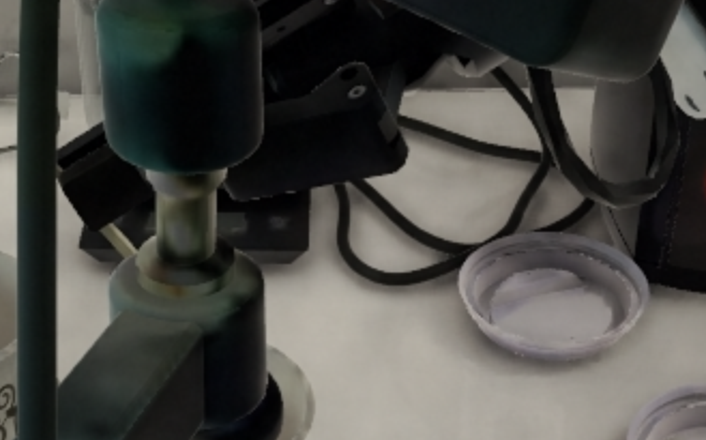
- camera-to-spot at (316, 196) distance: 36.6 in
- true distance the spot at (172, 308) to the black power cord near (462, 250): 22.3 in
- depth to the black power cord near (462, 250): 34.5 in
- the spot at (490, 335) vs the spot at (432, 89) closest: the spot at (490, 335)
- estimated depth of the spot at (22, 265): 10.2 in
